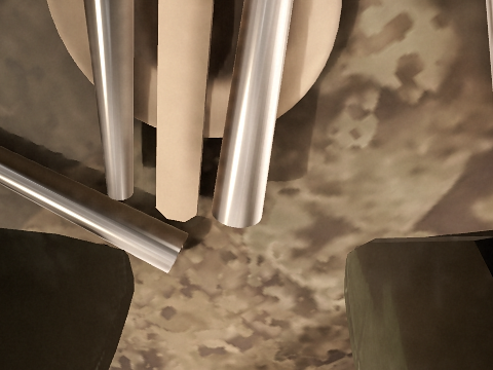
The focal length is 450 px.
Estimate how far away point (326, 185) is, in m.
0.198
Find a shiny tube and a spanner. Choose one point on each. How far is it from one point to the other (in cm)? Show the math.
Shiny tube: at (269, 28), depth ≈ 13.9 cm
Spanner: at (189, 59), depth ≈ 15.8 cm
Offset across the image ≈ 2.9 cm
Depth offset = 15.8 − 13.9 = 1.9 cm
Distance = √(offset across the image² + depth offset²) = √(2.9² + 1.9²) = 3.5 cm
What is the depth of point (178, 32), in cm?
15.4
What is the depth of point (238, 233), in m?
0.217
